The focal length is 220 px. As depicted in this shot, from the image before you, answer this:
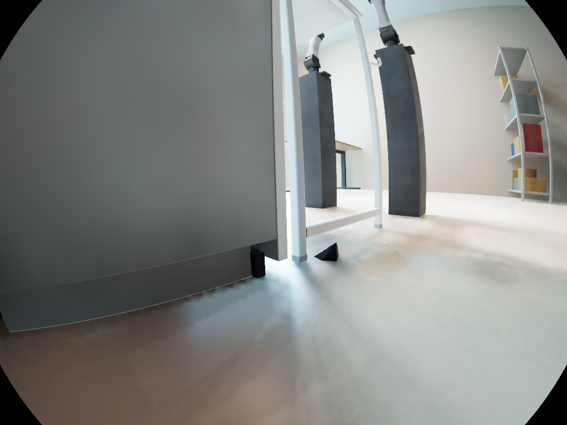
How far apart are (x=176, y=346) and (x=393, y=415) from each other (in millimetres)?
184

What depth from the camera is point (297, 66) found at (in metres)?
0.346

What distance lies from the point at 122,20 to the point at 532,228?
1.156 metres

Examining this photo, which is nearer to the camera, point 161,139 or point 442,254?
point 161,139

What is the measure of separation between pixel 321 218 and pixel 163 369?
29.59 inches

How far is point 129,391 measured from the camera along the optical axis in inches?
3.80

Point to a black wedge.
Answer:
[333, 254]

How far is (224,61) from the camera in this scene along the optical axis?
0.245 metres

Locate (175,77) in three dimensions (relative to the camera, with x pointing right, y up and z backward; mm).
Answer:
(-127, 159, -206)

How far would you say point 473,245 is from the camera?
380mm

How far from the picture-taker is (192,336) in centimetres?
17.9

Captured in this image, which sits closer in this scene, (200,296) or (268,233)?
(200,296)

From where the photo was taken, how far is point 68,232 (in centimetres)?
14.5

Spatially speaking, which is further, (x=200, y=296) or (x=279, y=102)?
(x=279, y=102)

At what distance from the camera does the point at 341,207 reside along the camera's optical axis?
1.184 metres

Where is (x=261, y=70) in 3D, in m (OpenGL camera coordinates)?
(-0.033, 0.216, -0.288)

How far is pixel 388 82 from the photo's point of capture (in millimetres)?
763

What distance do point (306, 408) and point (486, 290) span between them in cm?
27.9
